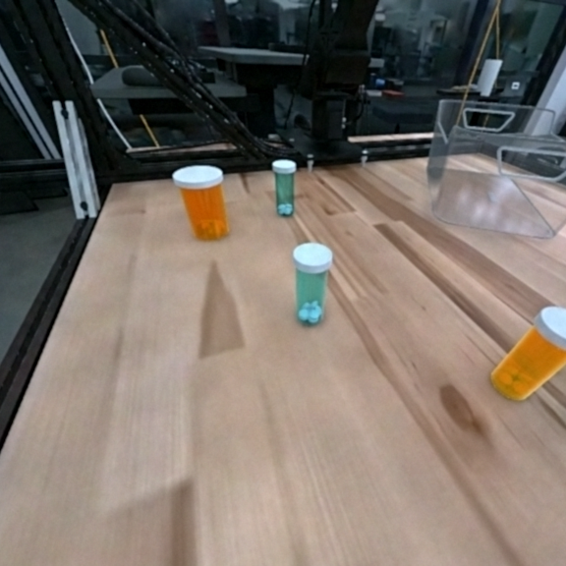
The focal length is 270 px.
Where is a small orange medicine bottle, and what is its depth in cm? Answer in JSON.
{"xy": [534, 368], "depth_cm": 15.4}
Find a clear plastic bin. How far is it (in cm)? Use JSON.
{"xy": [468, 176], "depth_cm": 30.2}
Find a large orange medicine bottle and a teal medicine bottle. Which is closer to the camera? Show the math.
Large orange medicine bottle: at (201, 210), depth ≈ 27.4 cm
Teal medicine bottle: at (315, 293), depth ≈ 19.0 cm
Compare the depths: 19.0 < 27.4
Closer: teal medicine bottle
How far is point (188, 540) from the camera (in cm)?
12.0
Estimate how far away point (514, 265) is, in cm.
28.9
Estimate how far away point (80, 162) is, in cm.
32.9
